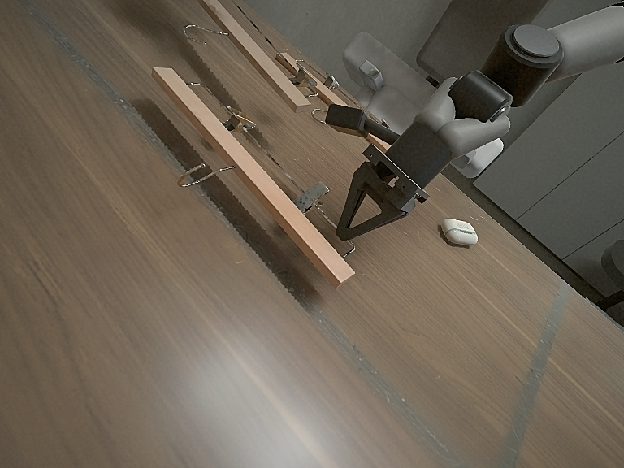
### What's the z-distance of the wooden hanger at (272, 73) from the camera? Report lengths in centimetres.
50.4 centimetres

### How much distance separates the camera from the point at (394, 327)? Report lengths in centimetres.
42.2 centimetres

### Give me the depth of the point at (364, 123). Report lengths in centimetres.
40.0 centimetres

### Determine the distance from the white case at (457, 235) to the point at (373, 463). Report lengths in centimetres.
36.4 centimetres

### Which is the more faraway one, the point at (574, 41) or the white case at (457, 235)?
The white case at (457, 235)

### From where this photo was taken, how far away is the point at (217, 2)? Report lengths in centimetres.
57.7 centimetres

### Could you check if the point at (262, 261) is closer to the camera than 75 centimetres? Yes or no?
Yes

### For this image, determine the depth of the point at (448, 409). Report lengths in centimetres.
38.1 centimetres

